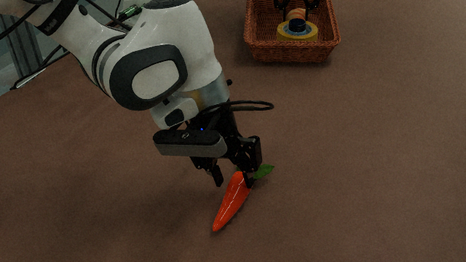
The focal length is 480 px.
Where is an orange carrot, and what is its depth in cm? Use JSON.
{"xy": [237, 192], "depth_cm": 85.9}
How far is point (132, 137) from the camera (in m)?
1.043
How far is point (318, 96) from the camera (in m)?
1.147
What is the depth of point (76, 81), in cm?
122.1
